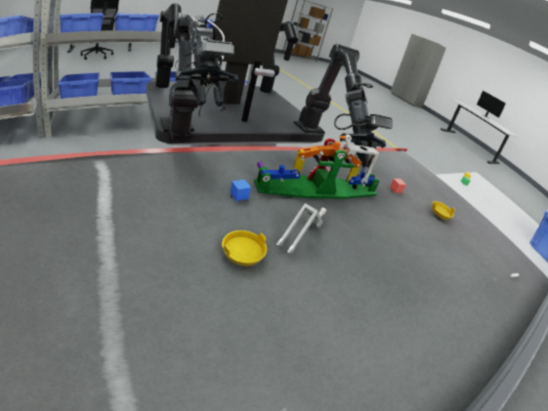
Please tell me the depth of the lever at (275, 173) as seen from the camera.
[a] 27.7 cm [b] 46.0 cm [c] 76.5 cm
=> [c]
So how far away from us is the long grey bar at (504, 385) in this picture?
[a] 14.0 cm [b] 21.7 cm [c] 33.6 cm
=> [c]
Estimate depth: the white toy at (350, 147).
[a] 77.7 cm [b] 164.1 cm [c] 346.6 cm [d] 732.2 cm
=> [a]
